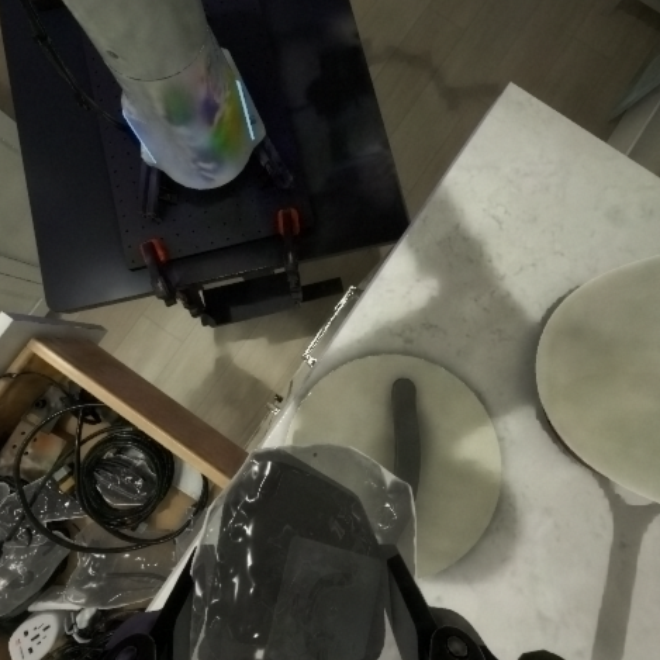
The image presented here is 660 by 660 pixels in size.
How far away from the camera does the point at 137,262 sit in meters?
0.38

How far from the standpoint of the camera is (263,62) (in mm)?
433

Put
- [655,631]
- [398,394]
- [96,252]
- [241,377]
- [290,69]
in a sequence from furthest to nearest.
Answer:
[241,377] → [290,69] → [96,252] → [655,631] → [398,394]

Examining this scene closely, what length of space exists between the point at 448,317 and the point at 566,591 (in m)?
0.27

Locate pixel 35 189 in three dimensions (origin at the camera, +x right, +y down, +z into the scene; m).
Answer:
(-0.490, -0.230, 0.378)

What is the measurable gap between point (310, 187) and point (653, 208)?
398 mm

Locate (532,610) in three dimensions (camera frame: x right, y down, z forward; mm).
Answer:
(179, 257, 256)

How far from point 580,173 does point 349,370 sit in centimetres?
31.3

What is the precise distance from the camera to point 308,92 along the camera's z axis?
0.45 meters

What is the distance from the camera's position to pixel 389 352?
260 mm

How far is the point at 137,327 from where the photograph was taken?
1091 mm

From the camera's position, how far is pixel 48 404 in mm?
347

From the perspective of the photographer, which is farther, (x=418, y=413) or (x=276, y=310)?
(x=276, y=310)

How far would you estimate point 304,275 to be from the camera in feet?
4.00

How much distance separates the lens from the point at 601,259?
29.8cm

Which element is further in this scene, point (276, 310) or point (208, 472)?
point (276, 310)

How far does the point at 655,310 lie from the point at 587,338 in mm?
37

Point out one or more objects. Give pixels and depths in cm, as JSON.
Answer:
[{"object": "dark grey block", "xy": [335, 527], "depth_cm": 9.8}]
